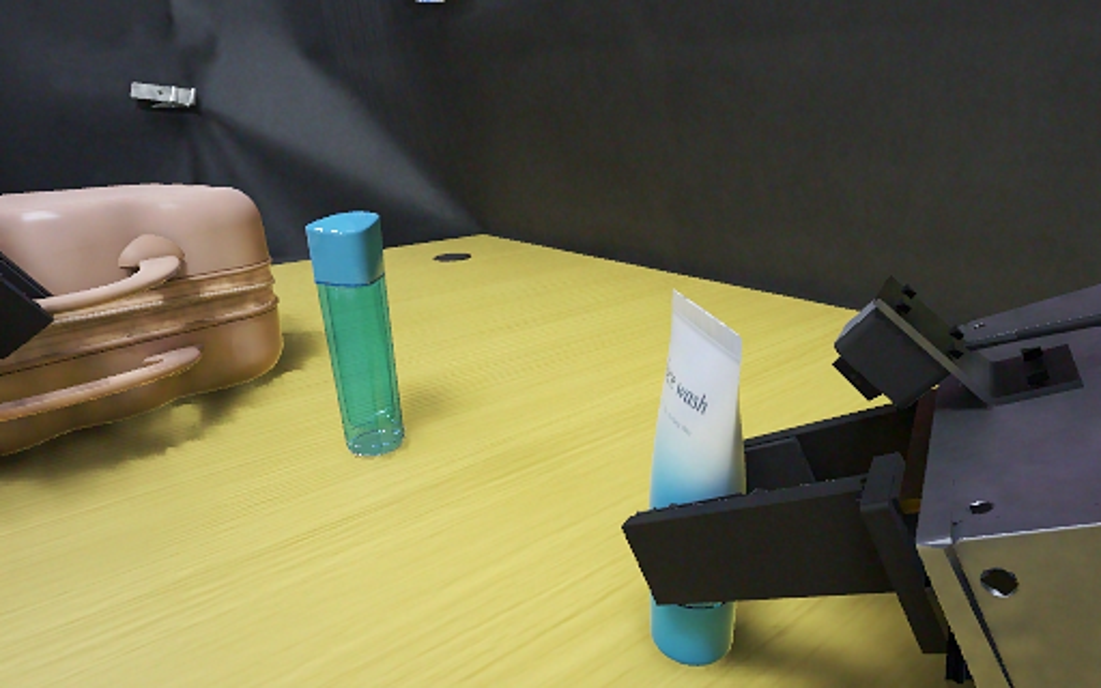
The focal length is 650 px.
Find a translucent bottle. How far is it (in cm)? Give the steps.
Position in the image: (360, 373)
Edge pixels: (350, 283), (373, 455)
Apparent span = sqrt((373 - 350)**2 + (455 - 283)**2) = 174 px
Real span ~ 10.2 cm
Distance = focal length * real span / apparent span = 650 * 10.2 / 174 = 38.1 cm
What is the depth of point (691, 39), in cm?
59.8
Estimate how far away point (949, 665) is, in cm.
12.4
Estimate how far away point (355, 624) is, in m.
0.253
